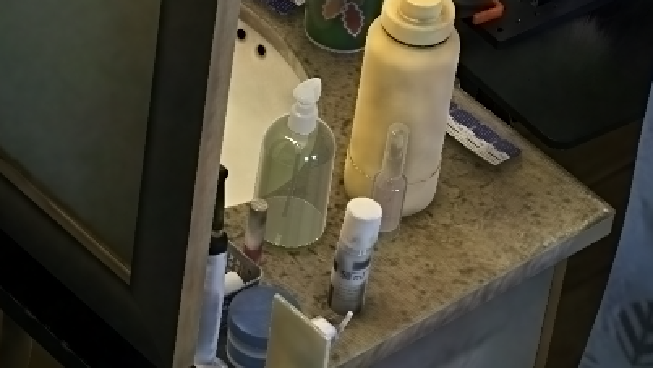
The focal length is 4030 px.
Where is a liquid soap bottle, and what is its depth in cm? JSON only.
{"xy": [290, 221], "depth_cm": 390.0}
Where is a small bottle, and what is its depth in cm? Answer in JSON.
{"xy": [339, 297], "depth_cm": 385.3}
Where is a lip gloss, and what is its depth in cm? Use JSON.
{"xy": [253, 227], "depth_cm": 381.2}
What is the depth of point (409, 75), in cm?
386.7
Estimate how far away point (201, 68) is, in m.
3.440
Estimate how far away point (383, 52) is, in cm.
387.0
